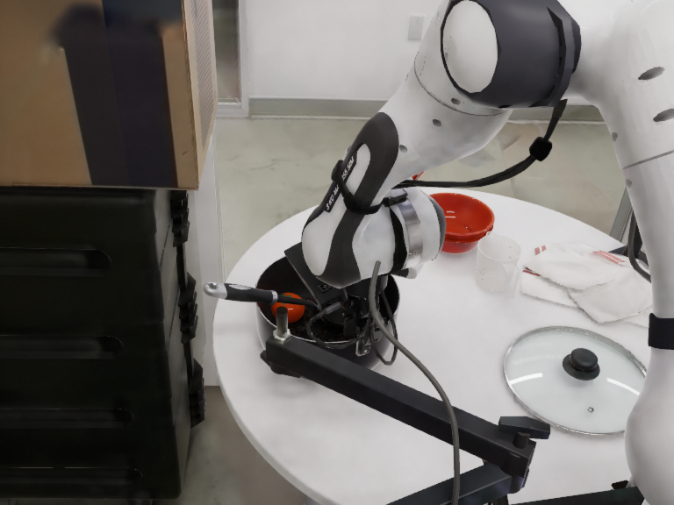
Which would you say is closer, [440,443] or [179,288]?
[440,443]

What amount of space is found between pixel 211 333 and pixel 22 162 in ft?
2.95

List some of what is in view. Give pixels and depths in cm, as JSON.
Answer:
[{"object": "black serving spoon", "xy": [245, 295], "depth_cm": 117.9}, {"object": "clear plastic cup", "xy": [504, 258], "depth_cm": 145.2}, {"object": "glass pot lid", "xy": [583, 362], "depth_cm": 120.7}]

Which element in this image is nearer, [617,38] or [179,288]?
[617,38]

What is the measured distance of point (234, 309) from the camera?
1357 mm

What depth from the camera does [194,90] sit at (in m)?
1.23

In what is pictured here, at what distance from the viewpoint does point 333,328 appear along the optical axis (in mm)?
1315

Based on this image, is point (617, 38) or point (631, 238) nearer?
point (617, 38)

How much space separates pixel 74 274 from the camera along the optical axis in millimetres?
1364

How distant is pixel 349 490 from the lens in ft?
3.48

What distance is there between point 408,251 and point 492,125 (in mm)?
224

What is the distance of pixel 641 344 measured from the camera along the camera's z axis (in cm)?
133.3

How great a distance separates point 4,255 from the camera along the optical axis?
134.2 centimetres

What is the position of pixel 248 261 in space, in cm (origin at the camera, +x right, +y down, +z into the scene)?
(-17.4, 1.8, 147.1)

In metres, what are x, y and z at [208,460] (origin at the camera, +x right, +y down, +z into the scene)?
(-0.340, 0.551, 1.967)

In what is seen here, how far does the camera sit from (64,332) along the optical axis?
144.1cm

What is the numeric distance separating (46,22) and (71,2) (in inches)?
2.09

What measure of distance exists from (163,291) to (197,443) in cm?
72.4
